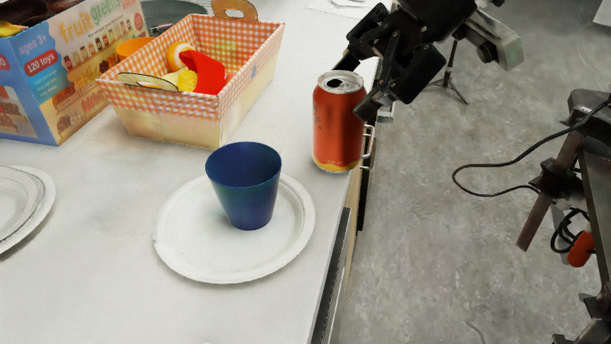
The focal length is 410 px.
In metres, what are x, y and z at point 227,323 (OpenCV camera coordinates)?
(-0.072, 0.140, 0.378)

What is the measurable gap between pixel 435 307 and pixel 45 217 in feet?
3.963

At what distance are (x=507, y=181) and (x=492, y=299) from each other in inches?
25.78

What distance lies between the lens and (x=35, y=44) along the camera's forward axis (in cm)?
52.6

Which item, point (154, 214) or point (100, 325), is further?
point (154, 214)

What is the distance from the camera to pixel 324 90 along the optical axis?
1.542 feet

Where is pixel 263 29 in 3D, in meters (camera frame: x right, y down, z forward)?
(-0.071, -0.244, 0.701)

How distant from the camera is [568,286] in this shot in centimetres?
141.7

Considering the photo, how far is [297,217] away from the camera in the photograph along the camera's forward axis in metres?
0.474

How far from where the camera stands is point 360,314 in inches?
52.65

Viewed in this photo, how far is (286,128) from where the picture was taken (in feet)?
2.043

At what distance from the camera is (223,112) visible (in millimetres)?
537

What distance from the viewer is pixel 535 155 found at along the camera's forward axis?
77.86 inches

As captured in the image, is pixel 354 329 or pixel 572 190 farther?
pixel 354 329

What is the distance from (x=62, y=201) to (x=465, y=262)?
4.463 feet

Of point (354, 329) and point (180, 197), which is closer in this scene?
point (180, 197)

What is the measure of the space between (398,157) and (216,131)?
5.028ft
